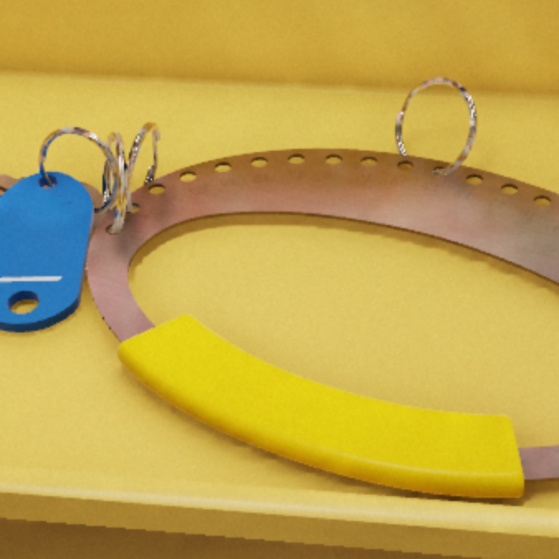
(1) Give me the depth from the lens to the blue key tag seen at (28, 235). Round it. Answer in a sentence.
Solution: The blue key tag seen at (28, 235) appears at a camera distance of 31 centimetres.
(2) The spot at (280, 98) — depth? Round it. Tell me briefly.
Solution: The scene depth at the spot at (280, 98) is 35 centimetres.
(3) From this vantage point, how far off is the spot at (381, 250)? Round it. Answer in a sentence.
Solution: Looking through the camera, the spot at (381, 250) is about 30 centimetres away.
